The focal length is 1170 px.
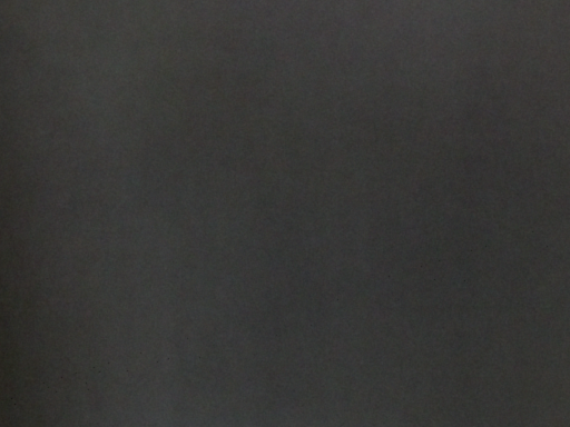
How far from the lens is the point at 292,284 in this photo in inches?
7.36

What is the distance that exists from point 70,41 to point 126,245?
33mm

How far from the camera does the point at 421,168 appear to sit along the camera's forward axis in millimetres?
178

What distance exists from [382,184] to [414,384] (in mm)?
36

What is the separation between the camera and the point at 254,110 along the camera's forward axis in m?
0.177

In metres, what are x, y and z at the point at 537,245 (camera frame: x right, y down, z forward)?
(0.040, 0.005, 0.181)

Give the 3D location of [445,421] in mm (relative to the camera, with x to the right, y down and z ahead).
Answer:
(27, 35, 195)

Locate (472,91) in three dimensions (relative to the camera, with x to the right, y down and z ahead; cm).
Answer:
(2.8, -1.8, 17.3)

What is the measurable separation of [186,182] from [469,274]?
4.7 centimetres

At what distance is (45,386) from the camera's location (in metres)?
0.198

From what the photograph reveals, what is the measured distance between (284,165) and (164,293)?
0.030 m

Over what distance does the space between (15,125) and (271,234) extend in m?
0.042

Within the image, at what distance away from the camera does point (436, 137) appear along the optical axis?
0.577ft

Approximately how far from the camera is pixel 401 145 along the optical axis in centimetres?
17.7

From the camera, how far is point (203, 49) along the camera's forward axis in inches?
6.84

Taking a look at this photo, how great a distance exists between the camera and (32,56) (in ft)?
0.578

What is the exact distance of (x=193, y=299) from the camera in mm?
190
